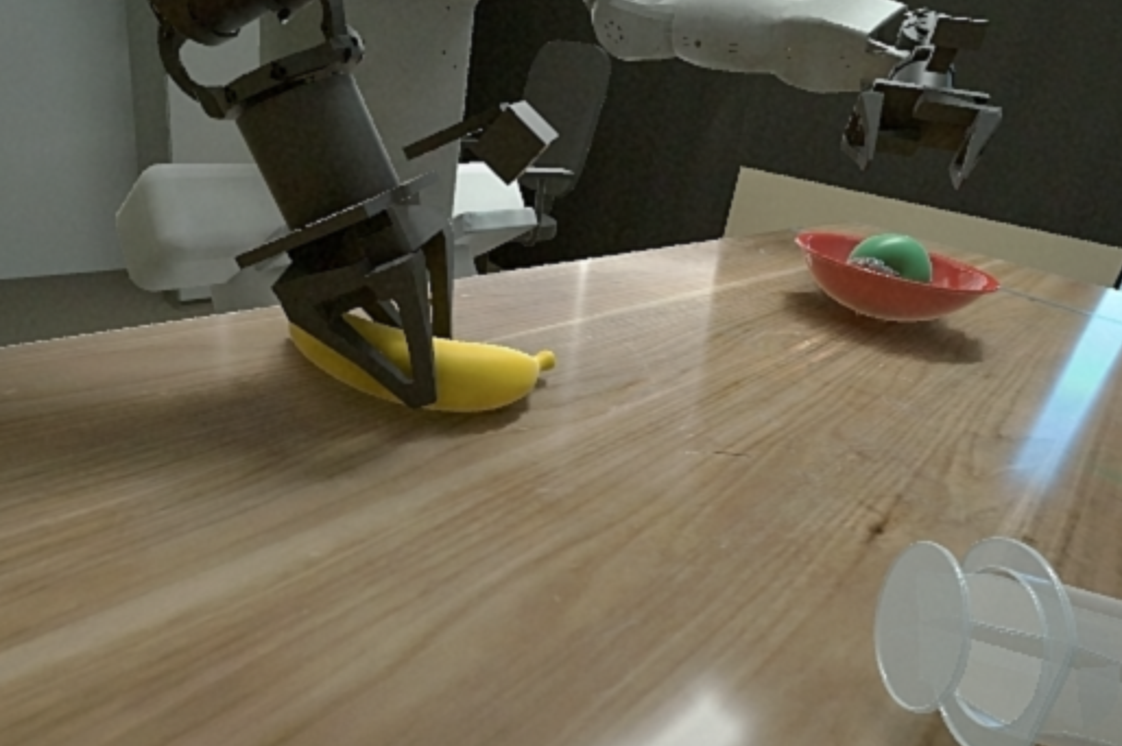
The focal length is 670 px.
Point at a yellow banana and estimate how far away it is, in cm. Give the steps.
Location: (468, 367)
Opposite edges: (487, 409), (494, 344)
Apparent size = sqrt((494 - 487)**2 + (409 - 344)**2) = 65 px
Actual size ~ 3.4 cm
Distance from the camera = focal length * actual size / apparent size = 670 * 3.4 / 65 = 35.0 cm
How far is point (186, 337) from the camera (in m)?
0.39
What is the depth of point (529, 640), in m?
0.22
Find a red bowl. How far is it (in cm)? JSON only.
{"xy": [861, 297], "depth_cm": 56.2}
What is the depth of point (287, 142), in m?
0.29
